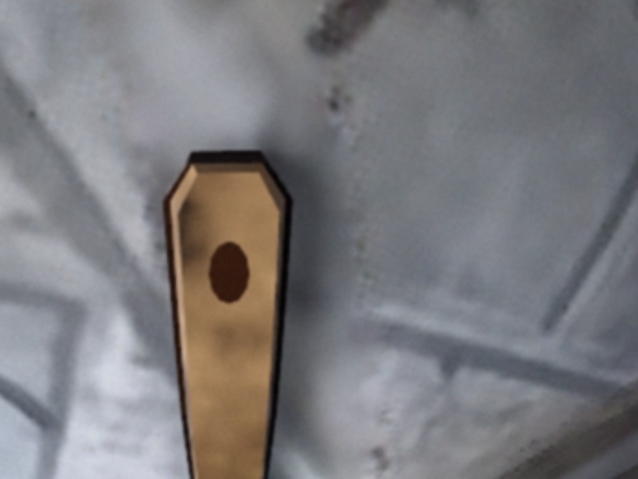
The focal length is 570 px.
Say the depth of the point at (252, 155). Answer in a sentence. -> The distance between the camera and the point at (252, 155) comes out to 96 mm.
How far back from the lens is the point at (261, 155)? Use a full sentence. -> The point at (261, 155) appears at a camera distance of 96 mm.
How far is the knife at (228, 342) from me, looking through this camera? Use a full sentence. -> The knife at (228, 342) has a depth from the camera of 100 mm.
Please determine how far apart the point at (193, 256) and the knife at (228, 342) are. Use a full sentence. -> The vector from the point at (193, 256) to the knife at (228, 342) has a length of 19 mm.
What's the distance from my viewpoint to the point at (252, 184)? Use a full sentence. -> The camera is separated from the point at (252, 184) by 89 mm.
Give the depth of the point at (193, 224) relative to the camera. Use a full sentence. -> The distance from the camera to the point at (193, 224) is 89 mm.
